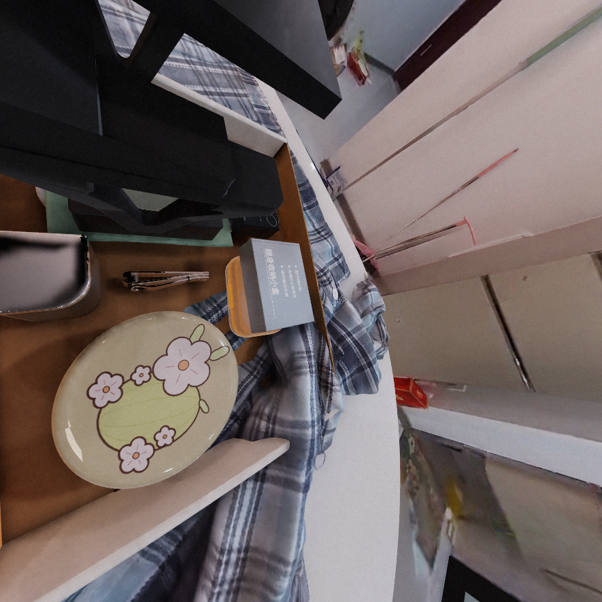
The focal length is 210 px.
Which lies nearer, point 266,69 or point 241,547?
point 266,69

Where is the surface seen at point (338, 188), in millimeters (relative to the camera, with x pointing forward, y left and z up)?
(1550, -254, 869)

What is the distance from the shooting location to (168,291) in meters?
0.14

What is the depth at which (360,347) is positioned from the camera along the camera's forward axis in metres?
0.21

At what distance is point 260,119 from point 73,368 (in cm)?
28.4

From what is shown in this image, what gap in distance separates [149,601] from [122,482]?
93 millimetres

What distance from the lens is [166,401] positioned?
0.09m

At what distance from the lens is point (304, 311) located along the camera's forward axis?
16.2 centimetres

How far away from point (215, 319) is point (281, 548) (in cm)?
13.5

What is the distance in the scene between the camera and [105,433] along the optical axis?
0.257ft

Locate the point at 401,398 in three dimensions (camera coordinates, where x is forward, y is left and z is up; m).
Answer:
(1.455, -0.607, -0.592)

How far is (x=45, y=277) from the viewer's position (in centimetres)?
7.2

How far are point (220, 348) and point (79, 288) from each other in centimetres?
6.6

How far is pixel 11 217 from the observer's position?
0.09 m

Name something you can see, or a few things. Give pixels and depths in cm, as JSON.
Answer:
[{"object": "orange plastic container", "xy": [237, 318], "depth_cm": 14.7}, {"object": "small silver black block", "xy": [12, 277], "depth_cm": 6.6}, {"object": "small gray box", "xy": [262, 260], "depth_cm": 14.3}, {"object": "silver nail clipper", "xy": [192, 277], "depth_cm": 14.2}]

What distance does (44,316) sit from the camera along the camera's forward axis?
8.3cm

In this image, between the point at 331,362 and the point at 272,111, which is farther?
the point at 272,111
